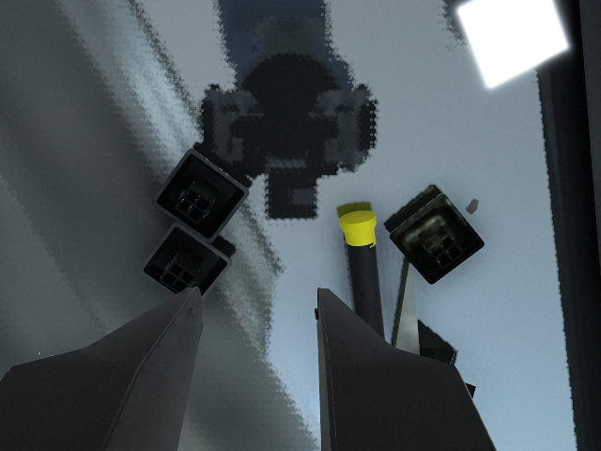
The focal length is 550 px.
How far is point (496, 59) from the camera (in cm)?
12.4
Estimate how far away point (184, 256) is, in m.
0.131
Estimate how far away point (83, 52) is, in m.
0.124
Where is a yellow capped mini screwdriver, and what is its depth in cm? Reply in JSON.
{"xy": [360, 225], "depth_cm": 12.7}
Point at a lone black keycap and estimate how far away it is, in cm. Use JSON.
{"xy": [444, 237], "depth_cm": 12.4}
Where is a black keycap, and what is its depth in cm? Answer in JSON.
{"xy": [178, 245], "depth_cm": 13.6}
